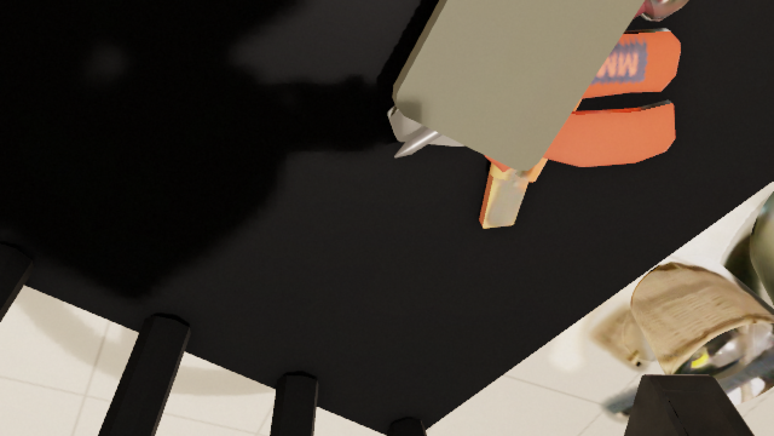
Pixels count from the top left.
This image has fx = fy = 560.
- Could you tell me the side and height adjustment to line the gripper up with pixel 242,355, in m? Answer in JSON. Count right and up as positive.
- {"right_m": -0.091, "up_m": -0.230}
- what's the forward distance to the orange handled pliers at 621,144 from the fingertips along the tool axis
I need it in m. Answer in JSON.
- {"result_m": 0.233}
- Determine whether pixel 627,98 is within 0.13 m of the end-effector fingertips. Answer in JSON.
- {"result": false}
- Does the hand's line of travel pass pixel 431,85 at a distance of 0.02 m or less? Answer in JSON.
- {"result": false}
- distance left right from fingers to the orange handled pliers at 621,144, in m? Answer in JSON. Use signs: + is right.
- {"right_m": 0.144}
